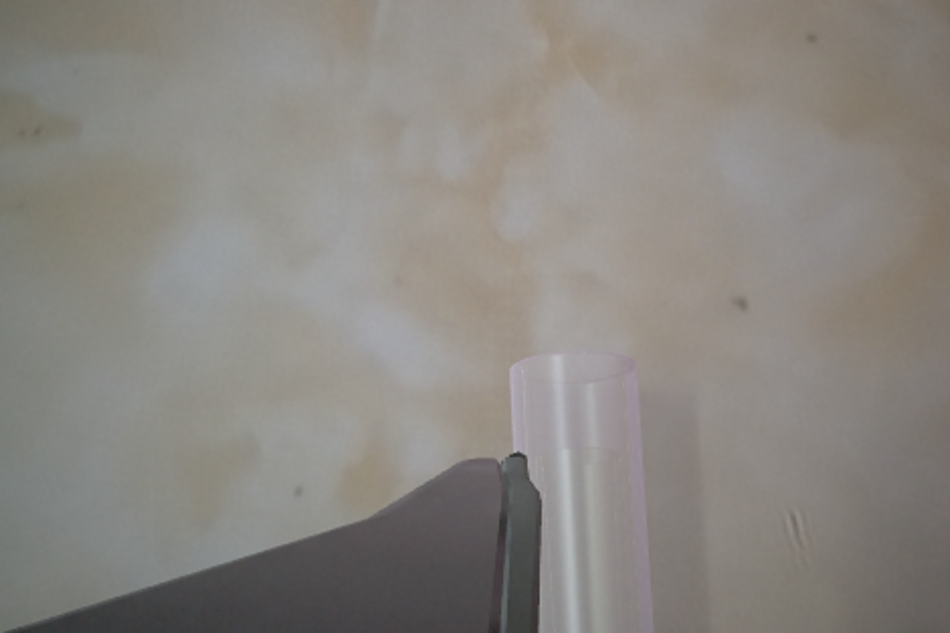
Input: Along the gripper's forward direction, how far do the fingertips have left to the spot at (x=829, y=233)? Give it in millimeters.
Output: 77 mm
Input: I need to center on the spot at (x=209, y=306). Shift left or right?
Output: left
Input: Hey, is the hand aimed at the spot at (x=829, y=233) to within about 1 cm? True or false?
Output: false
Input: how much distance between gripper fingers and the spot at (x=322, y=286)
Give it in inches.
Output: 3.3 in
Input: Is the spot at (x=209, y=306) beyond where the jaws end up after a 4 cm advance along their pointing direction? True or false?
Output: true
